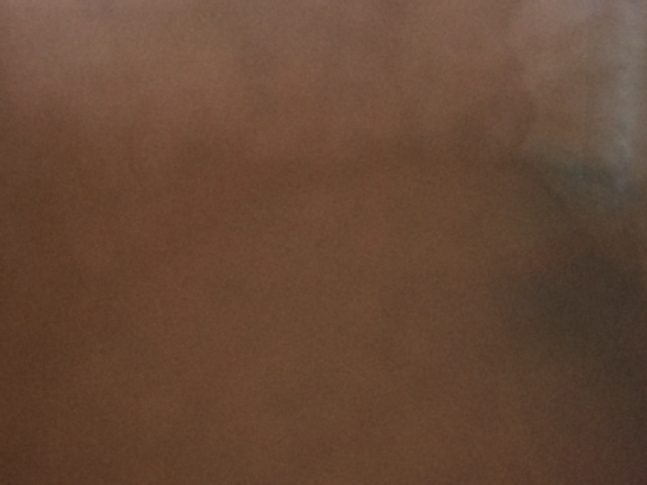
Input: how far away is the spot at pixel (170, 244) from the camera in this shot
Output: Around 10.6 inches.
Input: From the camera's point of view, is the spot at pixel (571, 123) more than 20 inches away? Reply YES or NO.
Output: NO.
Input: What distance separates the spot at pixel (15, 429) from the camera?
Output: It's 8.6 inches away.
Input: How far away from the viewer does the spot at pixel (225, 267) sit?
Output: 10.6 inches from the camera.
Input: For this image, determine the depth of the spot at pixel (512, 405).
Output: Close to 8.8 inches.
